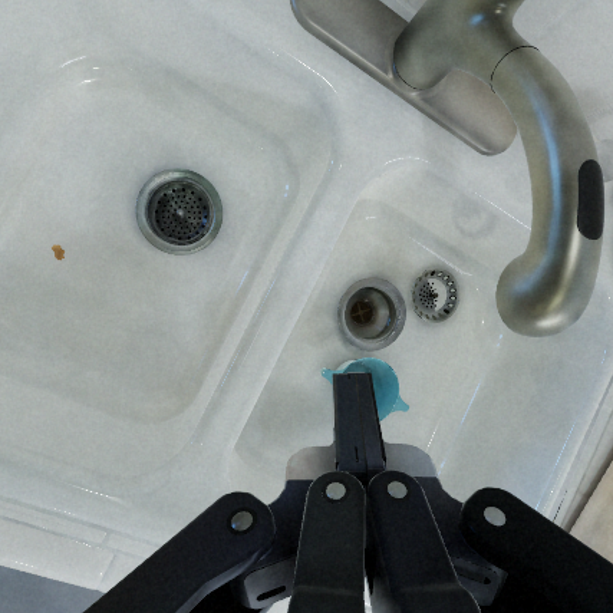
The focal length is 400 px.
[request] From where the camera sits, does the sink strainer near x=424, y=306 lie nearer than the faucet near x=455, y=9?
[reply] No
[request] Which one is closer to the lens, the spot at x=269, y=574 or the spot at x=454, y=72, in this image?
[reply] The spot at x=269, y=574
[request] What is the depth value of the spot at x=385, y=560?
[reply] 69 mm
